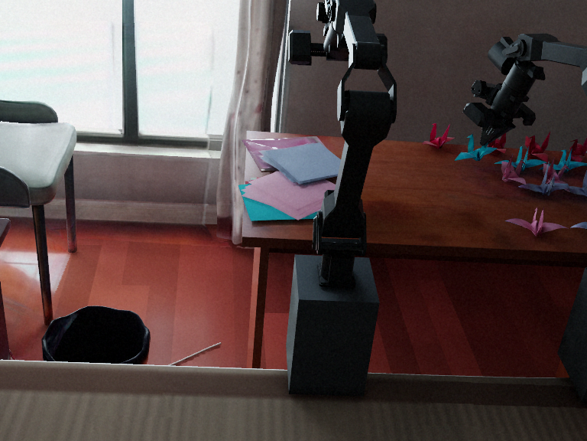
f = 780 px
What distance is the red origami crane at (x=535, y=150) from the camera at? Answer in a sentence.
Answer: Looking through the camera, the red origami crane at (x=535, y=150) is about 1.91 m away.
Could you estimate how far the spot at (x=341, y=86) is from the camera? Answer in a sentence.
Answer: The range from the camera to the spot at (x=341, y=86) is 1.14 m.
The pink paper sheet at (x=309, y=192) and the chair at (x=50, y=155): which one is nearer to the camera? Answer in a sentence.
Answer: Between the pink paper sheet at (x=309, y=192) and the chair at (x=50, y=155), the one closer to the camera is the pink paper sheet.
